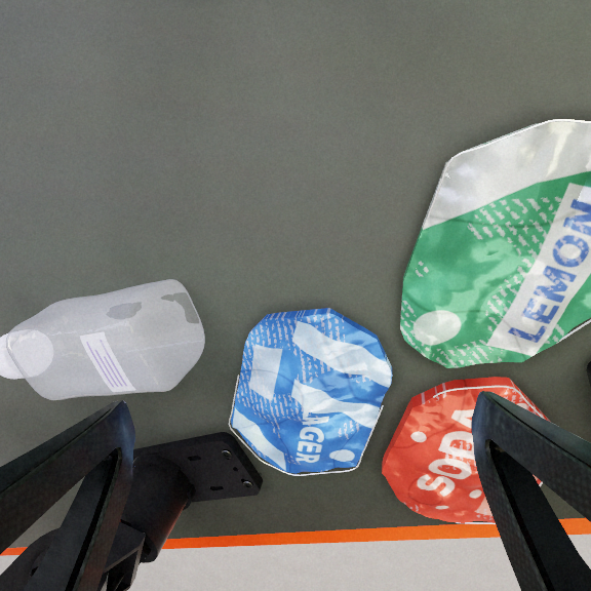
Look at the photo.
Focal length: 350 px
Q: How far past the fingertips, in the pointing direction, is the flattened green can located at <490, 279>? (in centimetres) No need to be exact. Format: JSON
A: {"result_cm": 10}
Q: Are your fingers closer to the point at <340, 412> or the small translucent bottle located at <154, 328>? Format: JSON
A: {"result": "small translucent bottle"}
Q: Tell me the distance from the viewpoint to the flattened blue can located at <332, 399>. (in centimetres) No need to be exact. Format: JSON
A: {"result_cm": 25}
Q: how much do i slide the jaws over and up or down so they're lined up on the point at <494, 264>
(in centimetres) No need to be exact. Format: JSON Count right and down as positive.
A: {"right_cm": 10, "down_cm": -1}
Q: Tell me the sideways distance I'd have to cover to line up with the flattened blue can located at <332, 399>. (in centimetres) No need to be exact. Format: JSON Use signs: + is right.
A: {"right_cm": 3}
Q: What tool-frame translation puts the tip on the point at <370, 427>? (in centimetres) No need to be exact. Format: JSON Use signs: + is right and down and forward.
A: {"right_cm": 6, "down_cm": 13, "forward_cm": 11}
